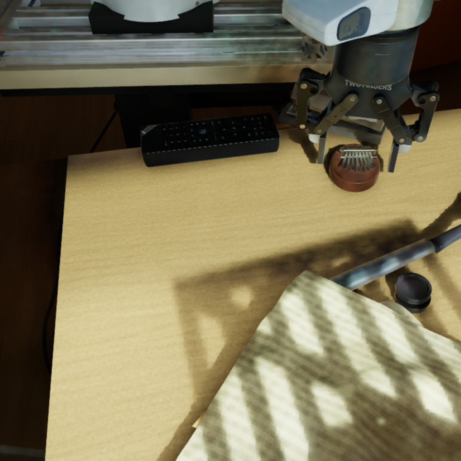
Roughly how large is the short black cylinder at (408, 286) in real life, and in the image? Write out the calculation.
Real size ≈ 3.2 cm
Endpoints: (396, 282), (430, 294)
Size in pixels = √((430 − 396)² + (294 − 282)²) = 36 px
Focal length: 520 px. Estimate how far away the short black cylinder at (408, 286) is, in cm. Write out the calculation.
Depth = focal length × real size ÷ size in pixels = 520 × 3.2 ÷ 36 = 46.2 cm
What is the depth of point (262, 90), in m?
0.800
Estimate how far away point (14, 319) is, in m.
1.342
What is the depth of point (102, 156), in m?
0.615
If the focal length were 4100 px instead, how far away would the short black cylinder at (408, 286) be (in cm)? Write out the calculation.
Depth = focal length × real size ÷ size in pixels = 4100 × 3.2 ÷ 36 = 364.4 cm
